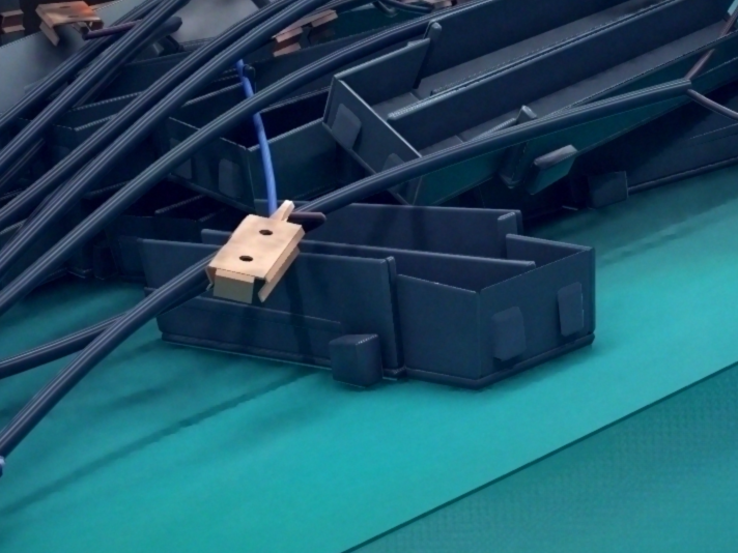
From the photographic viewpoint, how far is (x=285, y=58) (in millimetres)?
1103

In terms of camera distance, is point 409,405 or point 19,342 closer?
point 409,405

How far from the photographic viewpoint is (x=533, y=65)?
3.508ft

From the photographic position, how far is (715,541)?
0.798 meters

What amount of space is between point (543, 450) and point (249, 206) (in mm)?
206

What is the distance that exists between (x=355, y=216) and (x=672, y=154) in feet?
0.488

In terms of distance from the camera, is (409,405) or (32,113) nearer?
(409,405)

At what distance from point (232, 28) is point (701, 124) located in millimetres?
154

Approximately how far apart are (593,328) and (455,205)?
164mm

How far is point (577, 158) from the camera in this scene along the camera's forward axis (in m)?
1.112

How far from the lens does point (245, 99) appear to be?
1.051 metres

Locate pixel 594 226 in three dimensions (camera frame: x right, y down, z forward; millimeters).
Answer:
(68, -15, 1095)

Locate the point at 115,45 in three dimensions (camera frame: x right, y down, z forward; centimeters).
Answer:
(-7.8, -7.1, 111.4)

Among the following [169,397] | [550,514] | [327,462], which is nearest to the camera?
[550,514]

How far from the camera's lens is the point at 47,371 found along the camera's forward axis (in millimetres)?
1013

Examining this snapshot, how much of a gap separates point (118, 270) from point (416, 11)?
0.524 feet

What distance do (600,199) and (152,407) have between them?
0.206 metres

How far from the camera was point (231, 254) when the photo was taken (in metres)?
0.925

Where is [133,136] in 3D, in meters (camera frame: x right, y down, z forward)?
(-0.067, -0.040, 1.032)

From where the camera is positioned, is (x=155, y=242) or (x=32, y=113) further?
(x=32, y=113)

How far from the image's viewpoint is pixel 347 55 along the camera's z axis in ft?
3.515

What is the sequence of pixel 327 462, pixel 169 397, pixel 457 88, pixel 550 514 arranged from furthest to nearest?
pixel 457 88, pixel 169 397, pixel 327 462, pixel 550 514

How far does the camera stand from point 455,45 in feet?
3.537
